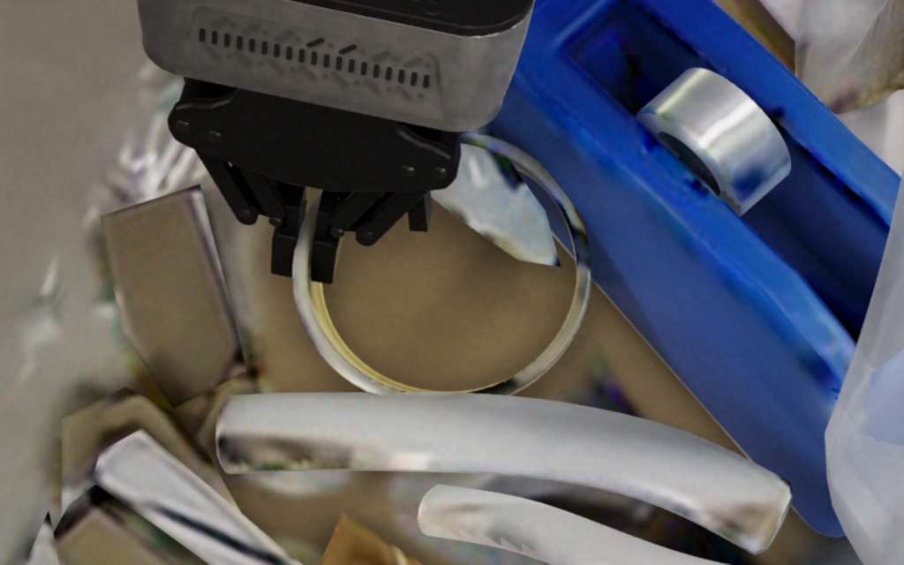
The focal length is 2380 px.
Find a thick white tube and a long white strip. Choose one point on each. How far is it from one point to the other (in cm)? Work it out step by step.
Thick white tube: at (719, 493), depth ~ 73.1 cm
Long white strip: at (144, 491), depth ~ 76.9 cm
Difference in the image plane ~ 18.2 cm
Depth difference = 76.9 - 73.1 = 3.8 cm
Straight-line distance = sqrt(difference in the image plane**2 + depth difference**2) = sqrt(18.2**2 + 3.8**2) = 18.6 cm
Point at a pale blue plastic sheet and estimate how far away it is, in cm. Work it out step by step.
Pixel: (482, 201)
Edges: (487, 238), (525, 183)
Apparent span = sqrt((525 - 487)**2 + (238 - 183)**2) = 67 px
True span ~ 2.3 cm
Distance from the camera = focal length * true span / apparent span = 2380 * 2.3 / 67 = 81.7 cm
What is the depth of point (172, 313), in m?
0.797
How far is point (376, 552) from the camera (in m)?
0.751
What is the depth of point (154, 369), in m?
0.794
